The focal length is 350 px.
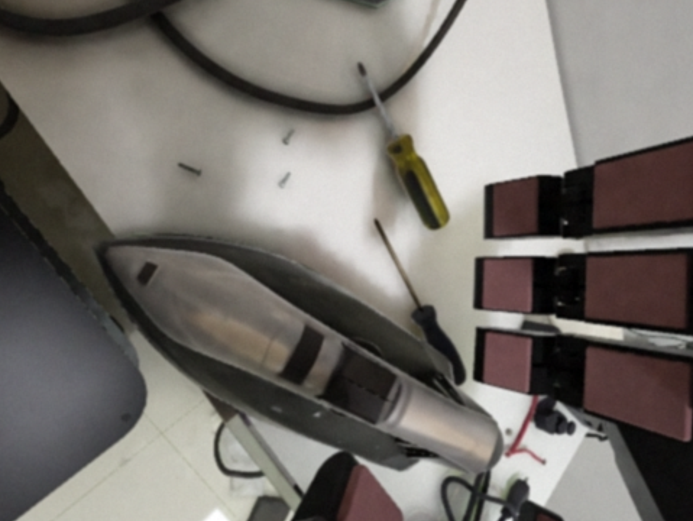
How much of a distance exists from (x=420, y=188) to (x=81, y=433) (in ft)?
1.82

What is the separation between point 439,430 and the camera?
0.570 feet

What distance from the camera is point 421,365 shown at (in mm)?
267

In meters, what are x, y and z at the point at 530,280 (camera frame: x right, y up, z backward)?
(0.078, -0.010, -0.160)

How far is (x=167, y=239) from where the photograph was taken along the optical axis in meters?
0.20

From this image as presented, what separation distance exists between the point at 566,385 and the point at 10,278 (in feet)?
1.89

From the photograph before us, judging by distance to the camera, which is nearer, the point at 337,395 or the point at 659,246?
the point at 337,395

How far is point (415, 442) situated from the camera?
0.17 m

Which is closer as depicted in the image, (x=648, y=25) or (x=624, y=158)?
(x=624, y=158)

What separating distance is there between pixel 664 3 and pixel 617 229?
403 mm

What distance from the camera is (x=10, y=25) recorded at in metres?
0.16

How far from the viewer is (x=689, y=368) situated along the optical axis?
0.377 feet

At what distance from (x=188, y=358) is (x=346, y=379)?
0.346 feet

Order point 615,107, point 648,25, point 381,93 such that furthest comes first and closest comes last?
point 615,107 > point 648,25 > point 381,93

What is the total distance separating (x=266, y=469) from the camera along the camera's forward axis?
277 mm

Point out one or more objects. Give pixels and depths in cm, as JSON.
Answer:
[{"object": "black tangled cord", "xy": [508, 511], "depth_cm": 42.5}, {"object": "yellow handled screwdriver", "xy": [405, 152], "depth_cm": 29.8}]

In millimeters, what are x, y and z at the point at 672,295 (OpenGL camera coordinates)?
(103, -13, -122)

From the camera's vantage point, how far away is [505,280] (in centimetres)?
16.7
